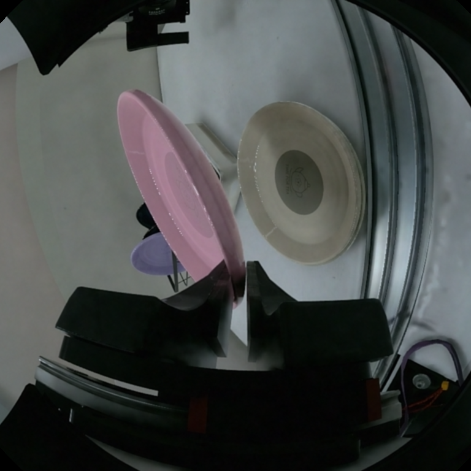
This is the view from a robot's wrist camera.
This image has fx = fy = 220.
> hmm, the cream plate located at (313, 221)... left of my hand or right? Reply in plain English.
I'm going with right.
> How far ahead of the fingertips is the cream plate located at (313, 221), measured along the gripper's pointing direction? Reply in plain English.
105 mm from the fingertips.
